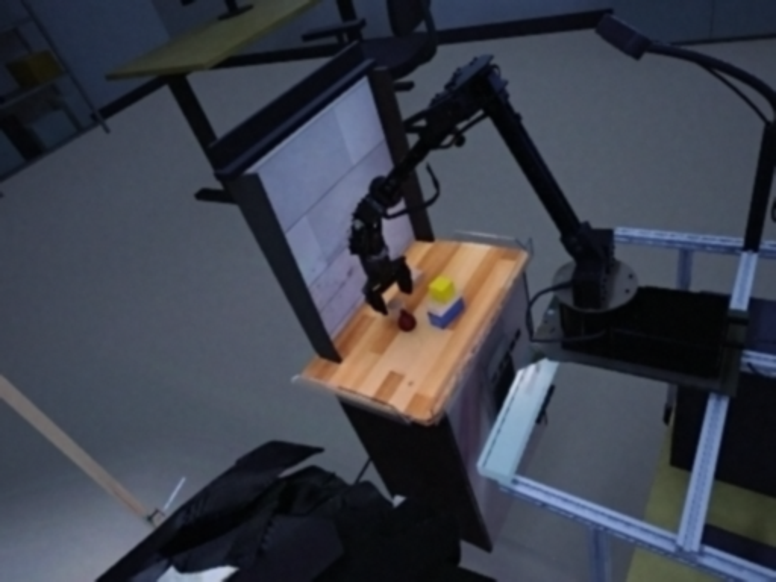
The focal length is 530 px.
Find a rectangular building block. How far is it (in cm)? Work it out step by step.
Location: (434, 319)
Opposite edges: (430, 323), (463, 308)
Size in pixels = √((463 − 430)² + (323 − 308)²) = 36 px
True size ≈ 6.3 cm
Distance from the camera = focal length × true size ÷ size in pixels = 530 × 6.3 ÷ 36 = 92.8 cm
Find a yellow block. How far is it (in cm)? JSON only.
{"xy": [441, 290], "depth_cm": 84.2}
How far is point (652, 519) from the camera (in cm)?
92.0
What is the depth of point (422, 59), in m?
2.313
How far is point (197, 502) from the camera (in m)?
0.741
